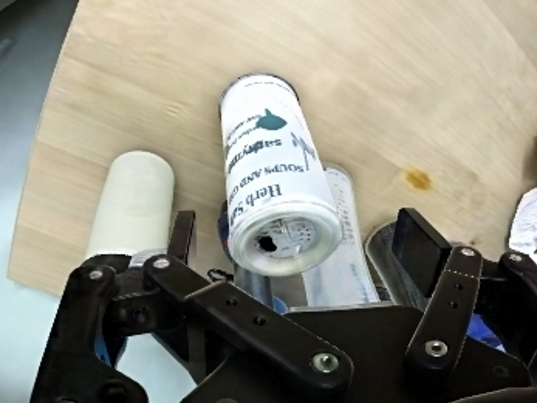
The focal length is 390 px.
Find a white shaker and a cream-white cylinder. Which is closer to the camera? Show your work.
White shaker: pixel (262, 205), depth ~ 14.9 cm
Cream-white cylinder: pixel (149, 197), depth ~ 23.1 cm
Comparison: 14.9 < 23.1
Closer: white shaker
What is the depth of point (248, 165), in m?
0.171
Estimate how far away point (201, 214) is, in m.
0.308
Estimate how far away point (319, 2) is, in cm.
19.6
